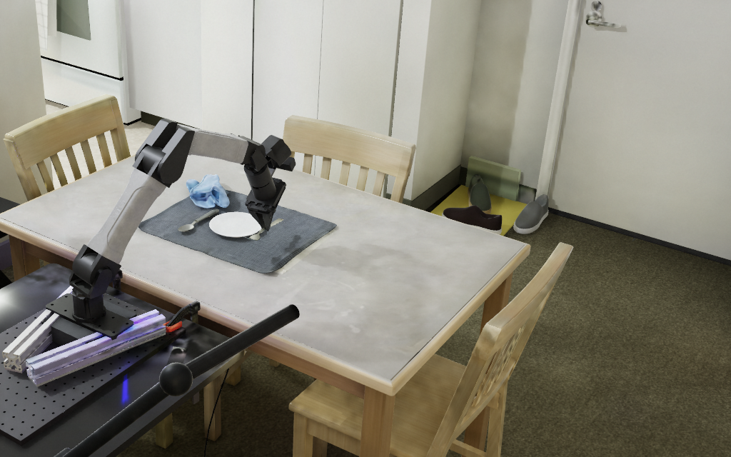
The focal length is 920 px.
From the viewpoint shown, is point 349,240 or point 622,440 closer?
point 349,240

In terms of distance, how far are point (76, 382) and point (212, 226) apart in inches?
26.48

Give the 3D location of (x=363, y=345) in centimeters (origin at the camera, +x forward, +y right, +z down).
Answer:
(202.4, -0.5, 25.6)

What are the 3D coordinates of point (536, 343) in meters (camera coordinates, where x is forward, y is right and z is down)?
(3.415, 0.632, 0.426)

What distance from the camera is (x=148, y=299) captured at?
227.3 cm

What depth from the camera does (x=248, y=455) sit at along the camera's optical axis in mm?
2785

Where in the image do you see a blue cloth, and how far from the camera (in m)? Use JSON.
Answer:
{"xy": [208, 196], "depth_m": 2.557}

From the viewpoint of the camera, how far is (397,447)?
2.193 meters

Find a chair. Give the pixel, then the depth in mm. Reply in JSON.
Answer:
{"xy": [103, 116], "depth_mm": 2845}

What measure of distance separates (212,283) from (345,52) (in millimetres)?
2054

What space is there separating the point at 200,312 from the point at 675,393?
184.9cm

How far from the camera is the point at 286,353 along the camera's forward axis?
208.9 centimetres

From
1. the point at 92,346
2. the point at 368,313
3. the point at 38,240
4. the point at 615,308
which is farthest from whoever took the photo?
the point at 615,308

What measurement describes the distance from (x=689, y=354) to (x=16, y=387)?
2.471m

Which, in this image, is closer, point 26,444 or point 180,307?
point 26,444

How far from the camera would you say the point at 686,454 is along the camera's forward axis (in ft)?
9.591

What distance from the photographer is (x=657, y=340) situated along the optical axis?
348.5 centimetres

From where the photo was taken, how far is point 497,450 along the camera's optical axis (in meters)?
2.522

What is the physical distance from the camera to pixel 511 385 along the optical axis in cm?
318.2
